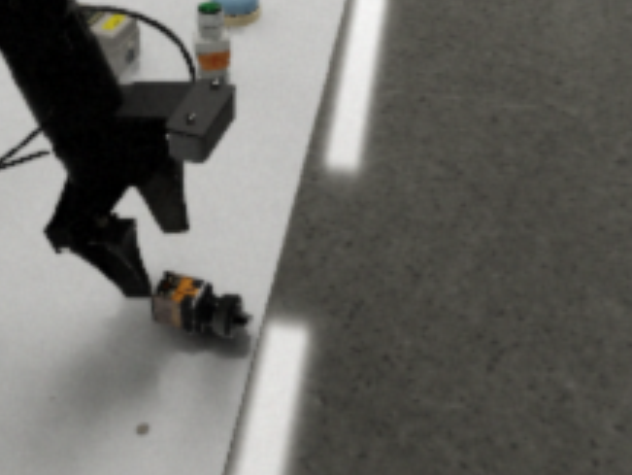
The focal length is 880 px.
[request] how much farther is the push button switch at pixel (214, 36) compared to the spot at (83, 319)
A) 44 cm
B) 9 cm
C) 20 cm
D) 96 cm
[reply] C) 20 cm
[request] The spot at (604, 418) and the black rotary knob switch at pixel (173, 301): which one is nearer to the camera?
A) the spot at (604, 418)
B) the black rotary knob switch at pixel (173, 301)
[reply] A) the spot at (604, 418)
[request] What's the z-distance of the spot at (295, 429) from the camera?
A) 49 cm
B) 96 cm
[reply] A) 49 cm
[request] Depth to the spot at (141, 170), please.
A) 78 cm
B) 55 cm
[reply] B) 55 cm
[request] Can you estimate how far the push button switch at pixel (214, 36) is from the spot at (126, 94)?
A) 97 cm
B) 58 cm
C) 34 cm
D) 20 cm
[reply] C) 34 cm
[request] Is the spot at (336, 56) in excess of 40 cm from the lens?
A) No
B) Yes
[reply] B) Yes
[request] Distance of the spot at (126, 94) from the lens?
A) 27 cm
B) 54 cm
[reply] B) 54 cm
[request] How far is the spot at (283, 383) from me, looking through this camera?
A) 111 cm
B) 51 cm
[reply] B) 51 cm
